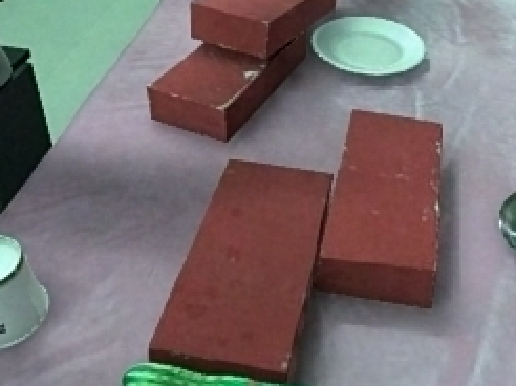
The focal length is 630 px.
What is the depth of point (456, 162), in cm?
79.3
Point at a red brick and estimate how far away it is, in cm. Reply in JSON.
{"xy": [271, 15], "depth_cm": 83.3}
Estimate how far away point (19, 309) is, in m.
0.55
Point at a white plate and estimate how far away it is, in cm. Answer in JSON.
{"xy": [380, 45], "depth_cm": 101.7}
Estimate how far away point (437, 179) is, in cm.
68.5
